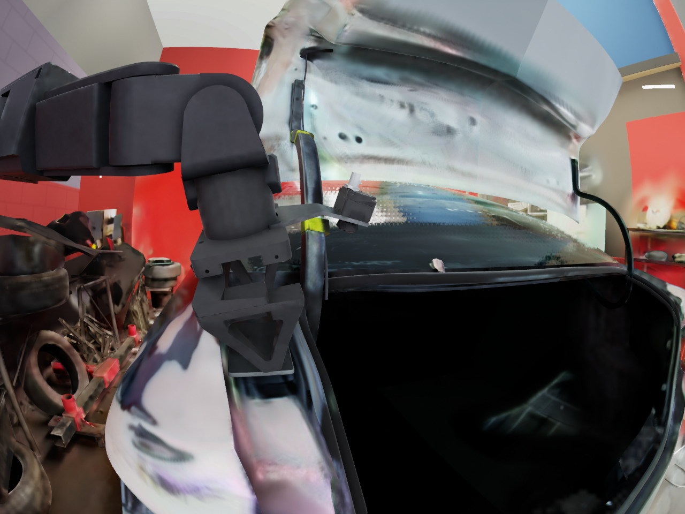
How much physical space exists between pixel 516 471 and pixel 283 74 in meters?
1.260

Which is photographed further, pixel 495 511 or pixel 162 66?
pixel 495 511

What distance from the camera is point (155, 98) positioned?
0.474ft

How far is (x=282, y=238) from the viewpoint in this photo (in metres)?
0.188

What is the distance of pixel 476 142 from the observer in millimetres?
757

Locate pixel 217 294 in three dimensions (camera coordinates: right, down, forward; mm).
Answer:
(-74, 22, 168)

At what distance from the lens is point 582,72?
0.577 meters

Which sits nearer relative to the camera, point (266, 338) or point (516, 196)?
point (266, 338)

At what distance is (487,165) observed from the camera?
2.555 ft

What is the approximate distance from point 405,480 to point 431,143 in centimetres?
94.0

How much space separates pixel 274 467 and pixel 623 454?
0.841 m

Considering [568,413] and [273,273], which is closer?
[273,273]

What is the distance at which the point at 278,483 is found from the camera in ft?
0.528

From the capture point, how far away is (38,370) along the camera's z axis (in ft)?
3.423

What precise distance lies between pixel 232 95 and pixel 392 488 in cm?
94.1

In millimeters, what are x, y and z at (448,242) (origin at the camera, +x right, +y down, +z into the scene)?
(196, -26, 540)

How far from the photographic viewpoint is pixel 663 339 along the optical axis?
1.753 feet

